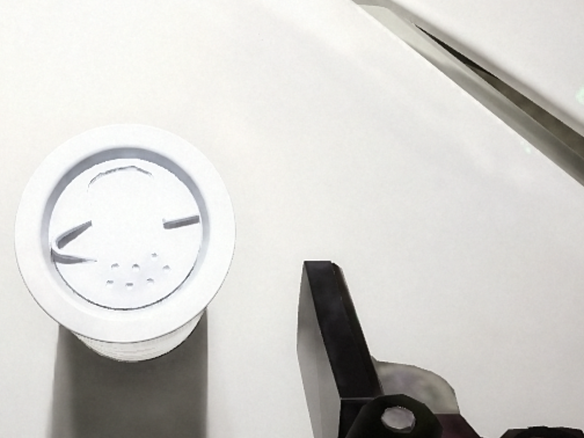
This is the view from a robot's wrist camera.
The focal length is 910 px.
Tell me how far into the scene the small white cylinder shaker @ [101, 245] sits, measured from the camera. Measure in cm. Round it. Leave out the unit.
17

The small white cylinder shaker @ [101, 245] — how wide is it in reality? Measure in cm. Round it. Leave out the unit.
4

